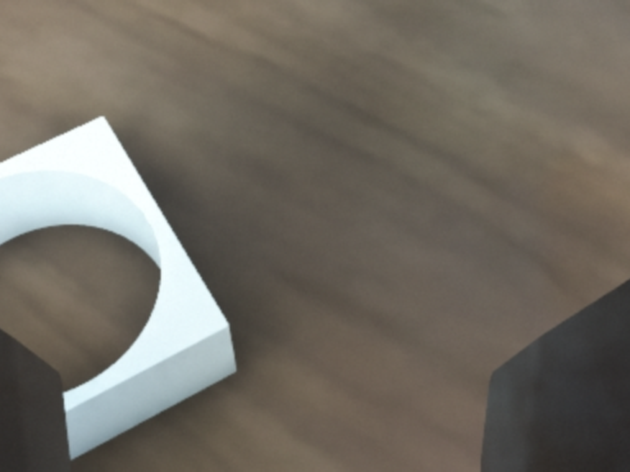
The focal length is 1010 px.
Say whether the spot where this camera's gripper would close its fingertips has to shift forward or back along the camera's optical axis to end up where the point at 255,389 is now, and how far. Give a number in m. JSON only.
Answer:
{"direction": "forward", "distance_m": 0.163}

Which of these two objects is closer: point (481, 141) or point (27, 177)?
point (27, 177)

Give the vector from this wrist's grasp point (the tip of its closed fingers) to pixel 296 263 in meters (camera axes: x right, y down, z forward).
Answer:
(-0.001, -0.010, 0.181)

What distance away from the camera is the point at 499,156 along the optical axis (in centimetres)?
29.5

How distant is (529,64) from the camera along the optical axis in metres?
0.311

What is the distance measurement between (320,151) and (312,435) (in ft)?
0.282

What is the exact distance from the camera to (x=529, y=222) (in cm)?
28.4

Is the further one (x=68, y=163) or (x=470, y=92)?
(x=470, y=92)

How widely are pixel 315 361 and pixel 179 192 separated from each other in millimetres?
65

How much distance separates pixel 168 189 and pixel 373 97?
0.068 m

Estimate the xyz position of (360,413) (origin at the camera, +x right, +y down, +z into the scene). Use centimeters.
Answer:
(1.1, 4.5, 25.6)

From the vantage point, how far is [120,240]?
0.921 feet

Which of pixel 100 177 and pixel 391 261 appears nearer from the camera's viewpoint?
pixel 100 177

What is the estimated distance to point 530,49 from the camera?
31.4 cm

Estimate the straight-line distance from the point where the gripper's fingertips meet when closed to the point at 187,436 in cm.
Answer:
16.3

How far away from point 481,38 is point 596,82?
0.037 meters

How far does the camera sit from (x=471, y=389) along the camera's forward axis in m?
0.259

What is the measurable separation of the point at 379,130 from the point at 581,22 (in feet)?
0.250

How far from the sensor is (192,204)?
287 mm

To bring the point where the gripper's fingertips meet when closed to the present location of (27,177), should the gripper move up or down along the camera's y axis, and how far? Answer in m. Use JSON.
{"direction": "up", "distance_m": 0.033}

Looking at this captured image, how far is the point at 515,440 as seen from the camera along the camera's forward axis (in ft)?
0.277

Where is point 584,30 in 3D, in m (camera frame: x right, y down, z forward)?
(0.084, -0.064, 0.318)

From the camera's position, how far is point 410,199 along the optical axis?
28.7 cm

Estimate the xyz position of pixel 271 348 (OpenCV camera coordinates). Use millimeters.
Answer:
(-11, 29, 265)

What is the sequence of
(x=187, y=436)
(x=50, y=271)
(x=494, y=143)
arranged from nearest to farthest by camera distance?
1. (x=187, y=436)
2. (x=50, y=271)
3. (x=494, y=143)

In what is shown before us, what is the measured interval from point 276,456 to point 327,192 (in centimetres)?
7.8

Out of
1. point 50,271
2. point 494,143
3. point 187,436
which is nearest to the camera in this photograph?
point 187,436
